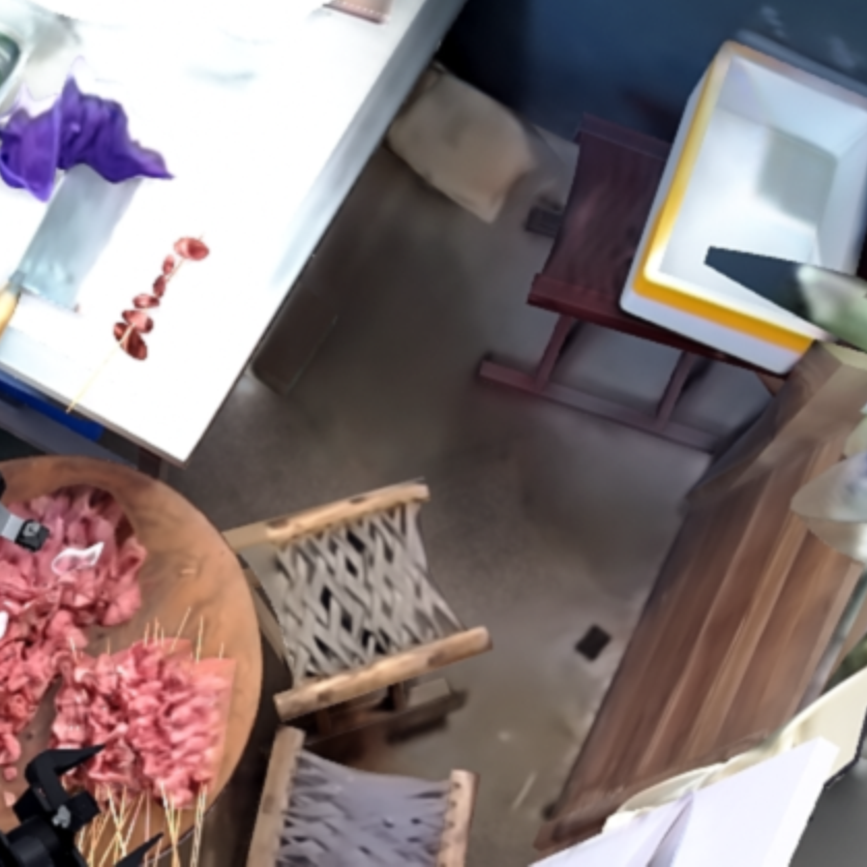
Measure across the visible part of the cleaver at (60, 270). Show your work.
Real size ≈ 9.7 cm
Endpoints: (22, 248), (97, 292)
Apparent size = √((97 - 22)² + (292 - 248)²) = 87 px
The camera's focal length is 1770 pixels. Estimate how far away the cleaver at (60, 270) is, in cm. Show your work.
Distance = focal length · real size / apparent size = 1770 · 9.7 / 87 = 197.3 cm
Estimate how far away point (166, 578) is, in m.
2.021
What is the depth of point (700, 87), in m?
2.328
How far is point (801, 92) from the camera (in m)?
2.299
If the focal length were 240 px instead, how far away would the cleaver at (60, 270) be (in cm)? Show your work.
Distance = focal length · real size / apparent size = 240 · 9.7 / 87 = 26.8 cm
